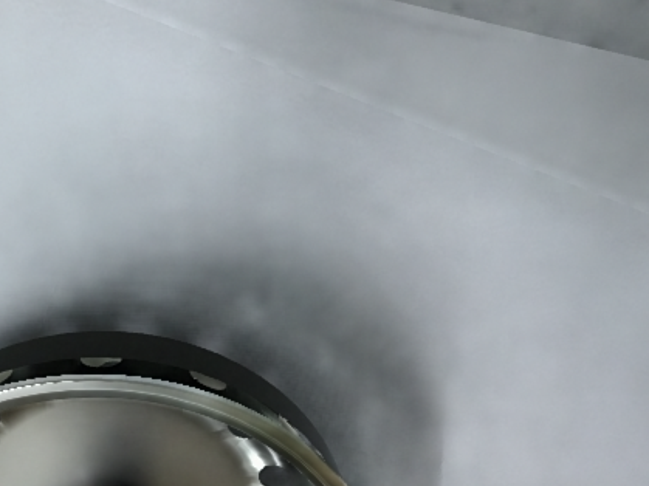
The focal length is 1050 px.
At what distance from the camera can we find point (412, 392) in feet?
0.559

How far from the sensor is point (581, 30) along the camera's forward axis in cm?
15.3

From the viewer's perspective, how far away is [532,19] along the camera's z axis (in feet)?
0.498

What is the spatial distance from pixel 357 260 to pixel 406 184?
14 mm

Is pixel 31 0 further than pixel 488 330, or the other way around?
pixel 488 330

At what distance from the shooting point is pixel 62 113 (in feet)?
0.479

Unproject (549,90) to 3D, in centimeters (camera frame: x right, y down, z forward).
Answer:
(3.2, -2.2, 15.4)

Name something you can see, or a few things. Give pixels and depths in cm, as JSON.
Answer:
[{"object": "sink drain strainer", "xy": [132, 479], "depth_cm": 16.6}]

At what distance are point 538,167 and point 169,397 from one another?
66 millimetres

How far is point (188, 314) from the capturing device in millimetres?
160

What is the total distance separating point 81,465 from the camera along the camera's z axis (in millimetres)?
164

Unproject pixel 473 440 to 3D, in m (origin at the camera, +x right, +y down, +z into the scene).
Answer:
(0.025, 0.033, 0.175)

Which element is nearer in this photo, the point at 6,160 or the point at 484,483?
the point at 6,160

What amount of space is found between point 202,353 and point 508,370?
0.173ft

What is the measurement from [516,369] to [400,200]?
0.036 metres

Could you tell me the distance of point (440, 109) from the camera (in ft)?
0.503

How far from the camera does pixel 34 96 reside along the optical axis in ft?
0.474

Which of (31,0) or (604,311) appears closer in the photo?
(31,0)
